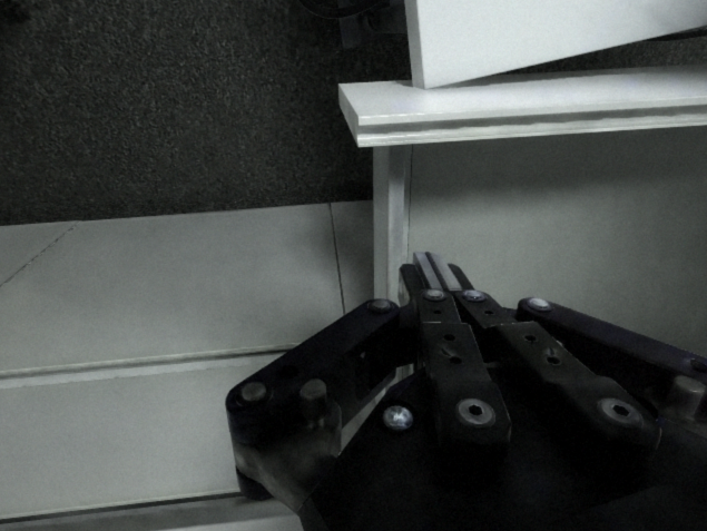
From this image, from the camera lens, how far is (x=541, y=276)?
0.444m

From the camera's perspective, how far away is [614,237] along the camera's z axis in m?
0.426

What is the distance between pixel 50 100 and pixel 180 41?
0.350 meters

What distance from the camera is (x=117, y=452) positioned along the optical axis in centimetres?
40.5

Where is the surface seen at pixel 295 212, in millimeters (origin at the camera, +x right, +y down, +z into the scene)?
(-139, -129, 927)

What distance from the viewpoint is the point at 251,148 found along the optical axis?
1015mm

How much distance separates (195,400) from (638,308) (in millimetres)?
548

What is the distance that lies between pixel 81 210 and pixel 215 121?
458mm

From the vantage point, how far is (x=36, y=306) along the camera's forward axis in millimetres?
631

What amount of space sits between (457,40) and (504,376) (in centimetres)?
25.6

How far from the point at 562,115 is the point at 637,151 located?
0.707ft

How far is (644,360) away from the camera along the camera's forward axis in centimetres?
9.7

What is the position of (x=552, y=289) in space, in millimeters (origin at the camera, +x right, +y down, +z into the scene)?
(231, 28, 455)

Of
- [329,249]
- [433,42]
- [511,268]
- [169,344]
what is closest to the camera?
[433,42]

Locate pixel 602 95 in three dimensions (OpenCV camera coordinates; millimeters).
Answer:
(152, -104, 236)

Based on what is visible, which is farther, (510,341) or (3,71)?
(3,71)

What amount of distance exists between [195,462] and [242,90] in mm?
842

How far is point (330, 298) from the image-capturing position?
0.621 meters

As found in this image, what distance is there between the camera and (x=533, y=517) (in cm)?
6.2

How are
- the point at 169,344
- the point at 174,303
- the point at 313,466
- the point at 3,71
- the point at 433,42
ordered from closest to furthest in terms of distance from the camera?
the point at 313,466 → the point at 433,42 → the point at 169,344 → the point at 174,303 → the point at 3,71

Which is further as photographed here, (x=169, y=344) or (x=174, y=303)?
(x=174, y=303)

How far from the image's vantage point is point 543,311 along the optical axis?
11.6 cm

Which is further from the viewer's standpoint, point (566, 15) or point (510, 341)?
point (566, 15)
